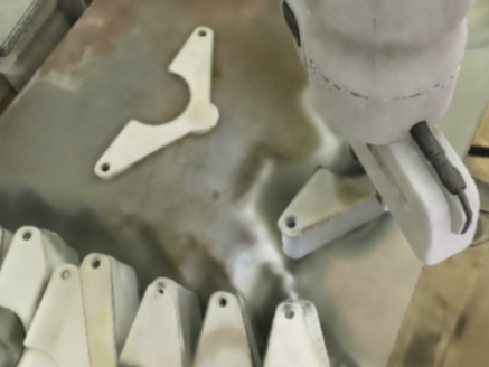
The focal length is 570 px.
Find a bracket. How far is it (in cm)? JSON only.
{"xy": [334, 197], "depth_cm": 46.6}
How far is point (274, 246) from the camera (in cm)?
52.4
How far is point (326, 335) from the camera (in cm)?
49.1
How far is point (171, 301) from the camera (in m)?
0.441
